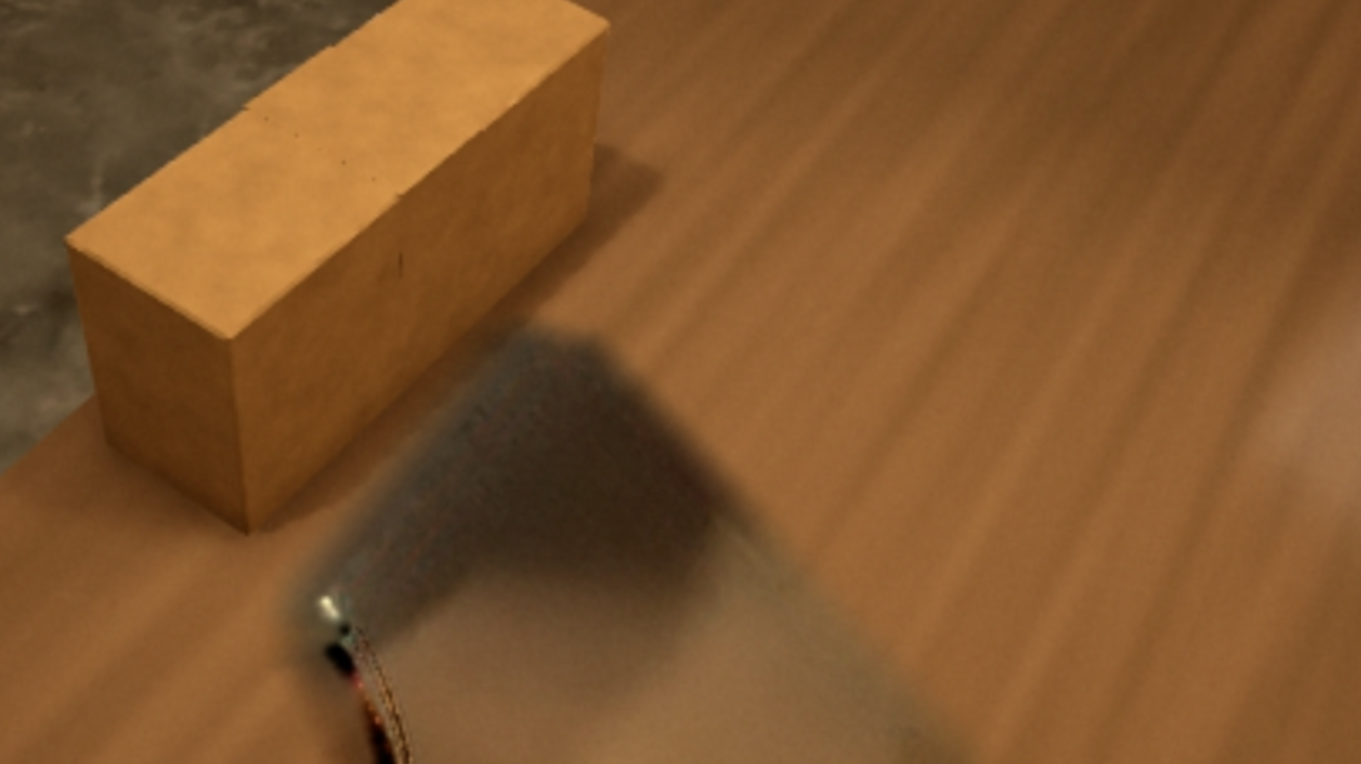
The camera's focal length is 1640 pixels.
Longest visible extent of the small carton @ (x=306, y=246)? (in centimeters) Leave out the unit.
21.1

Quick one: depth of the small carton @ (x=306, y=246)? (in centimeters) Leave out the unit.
47.7

